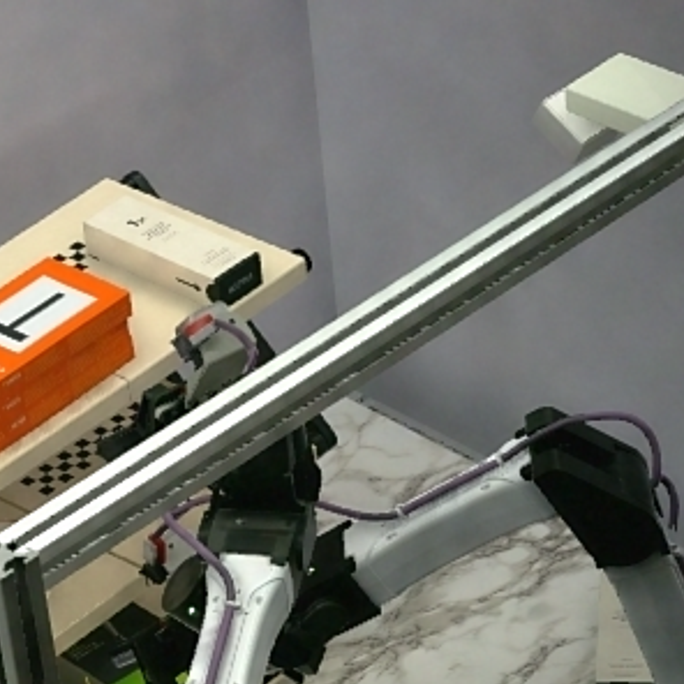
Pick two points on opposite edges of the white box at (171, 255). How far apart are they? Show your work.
Real size ≈ 6.4 cm
Edges: (159, 285), (186, 222)
Size in pixels = √((186 - 159)² + (285 - 222)²) = 69 px
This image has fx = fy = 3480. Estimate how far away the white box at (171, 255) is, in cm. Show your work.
Distance = focal length · real size / size in pixels = 3480 · 6.4 / 69 = 322.8 cm
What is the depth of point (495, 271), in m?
2.065
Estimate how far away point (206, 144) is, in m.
3.482
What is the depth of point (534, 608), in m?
3.363
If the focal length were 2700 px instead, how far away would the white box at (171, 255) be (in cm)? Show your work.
Distance = focal length · real size / size in pixels = 2700 · 6.4 / 69 = 250.4 cm
